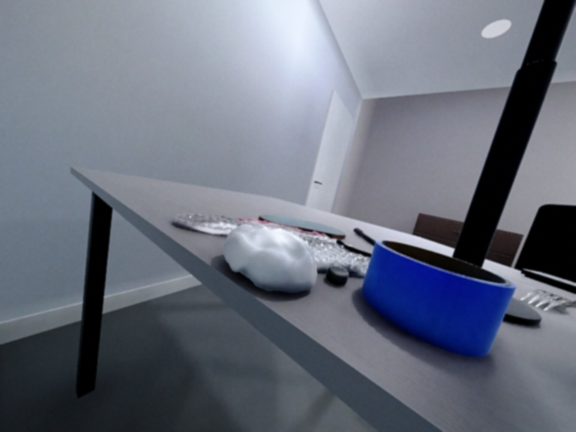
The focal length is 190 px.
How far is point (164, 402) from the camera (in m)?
0.65
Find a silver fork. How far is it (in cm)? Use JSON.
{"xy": [553, 297], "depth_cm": 22.4}
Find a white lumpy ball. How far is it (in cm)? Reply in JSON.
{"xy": [284, 268], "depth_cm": 11.8}
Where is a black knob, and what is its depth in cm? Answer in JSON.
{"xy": [342, 274], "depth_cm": 15.6}
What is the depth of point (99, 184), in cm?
34.8
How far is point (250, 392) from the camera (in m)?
0.74
